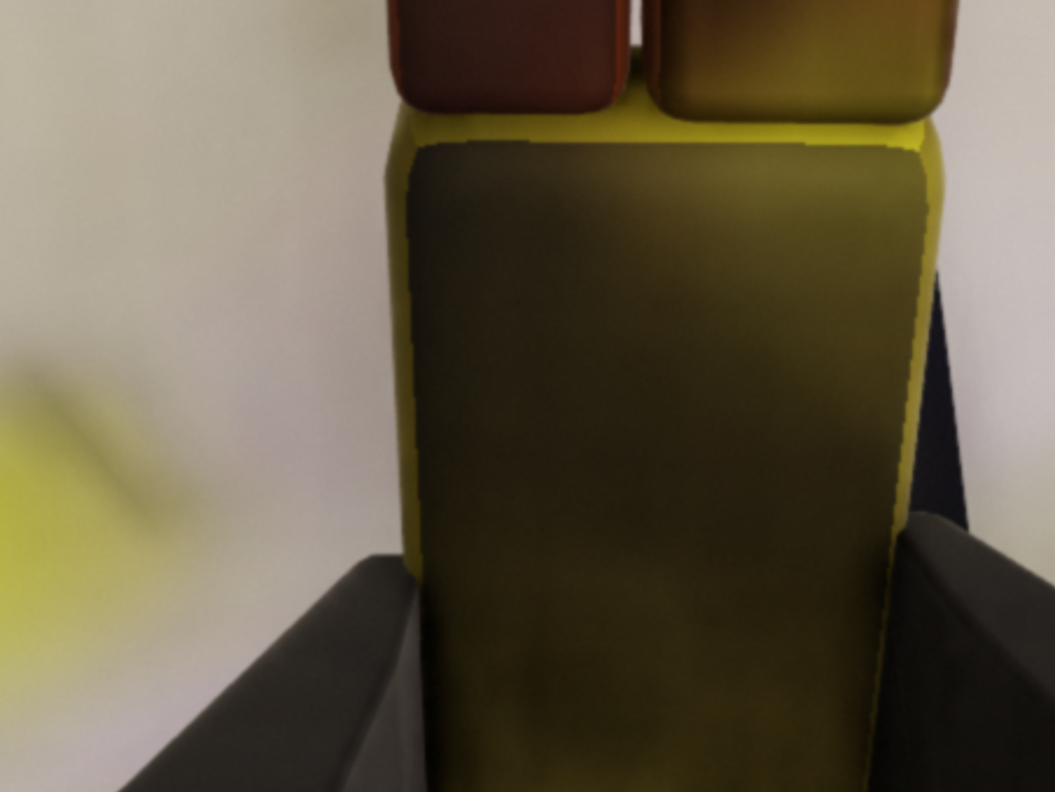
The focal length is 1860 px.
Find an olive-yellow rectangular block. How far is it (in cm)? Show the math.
Position in the image: (713, 671)
Endpoints: (402, 515), (907, 515)
Apparent size = 907 - 402 = 505 px
Actual size ≈ 2.2 cm
Depth = focal length · actual size / apparent size = 1860 · 2.2 / 505 = 8.1 cm
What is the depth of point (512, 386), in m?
0.077
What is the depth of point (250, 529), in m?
0.170
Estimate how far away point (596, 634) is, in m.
0.083
